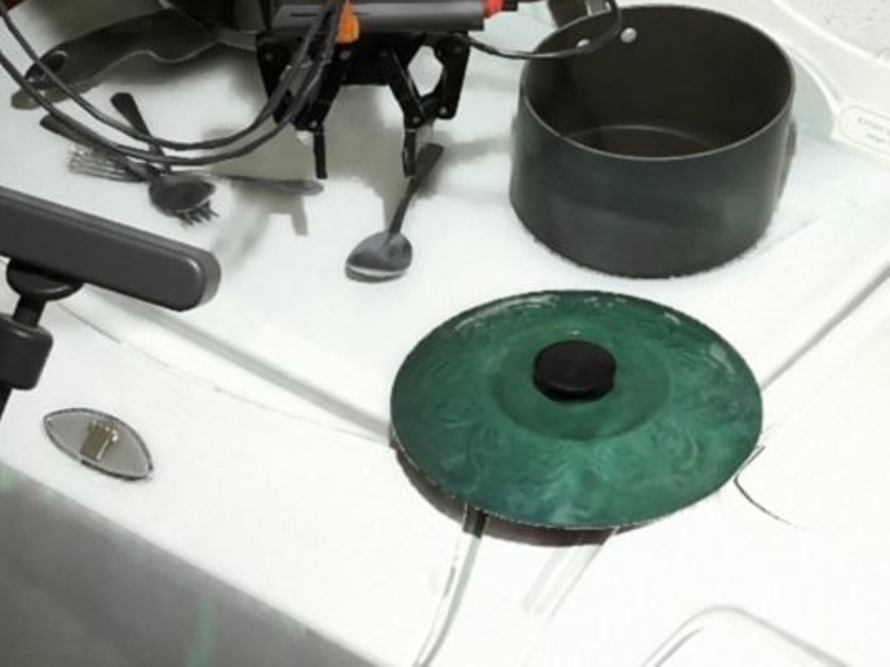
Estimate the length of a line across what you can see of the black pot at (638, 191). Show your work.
Physical size ≈ 18.2 cm
Opposite edges: (516, 126), (783, 154)
Apparent size = √((783 - 516)² + (154 - 126)²) = 268 px
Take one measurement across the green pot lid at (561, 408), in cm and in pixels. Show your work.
Physical size ≈ 24.1 cm
Opposite edges: (390, 408), (763, 408)
Apparent size = 763 - 390 = 373 px
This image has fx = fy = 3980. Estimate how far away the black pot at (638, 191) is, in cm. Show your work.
Distance from the camera = focal length · physical size / apparent size = 3980 · 18.2 / 268 = 270.3 cm
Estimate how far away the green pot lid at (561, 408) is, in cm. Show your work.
Distance from the camera = focal length · physical size / apparent size = 3980 · 24.1 / 373 = 257.2 cm
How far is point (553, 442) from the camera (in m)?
2.52
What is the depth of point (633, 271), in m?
2.69
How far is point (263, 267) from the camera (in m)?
2.71
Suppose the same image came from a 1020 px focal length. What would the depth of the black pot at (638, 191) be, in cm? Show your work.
Distance from the camera = focal length · physical size / apparent size = 1020 · 18.2 / 268 = 69.3 cm
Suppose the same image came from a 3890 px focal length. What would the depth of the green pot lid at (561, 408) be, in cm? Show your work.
Distance from the camera = focal length · physical size / apparent size = 3890 · 24.1 / 373 = 251.3 cm
